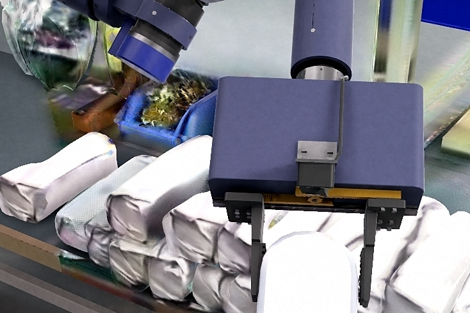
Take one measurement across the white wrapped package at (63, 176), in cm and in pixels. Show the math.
Physical size ≈ 20.2 cm
Endpoints: (0, 207), (116, 151)
Size in pixels = sqrt((116 - 0)^2 + (207 - 151)^2) = 129 px
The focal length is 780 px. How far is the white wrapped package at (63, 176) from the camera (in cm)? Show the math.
Distance from the camera = focal length * physical size / size in pixels = 780 * 20.2 / 129 = 122.1 cm
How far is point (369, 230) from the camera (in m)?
0.529
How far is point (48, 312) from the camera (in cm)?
211.9
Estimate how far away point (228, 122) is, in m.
0.550
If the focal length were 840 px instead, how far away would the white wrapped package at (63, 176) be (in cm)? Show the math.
Distance from the camera = focal length * physical size / size in pixels = 840 * 20.2 / 129 = 131.5 cm
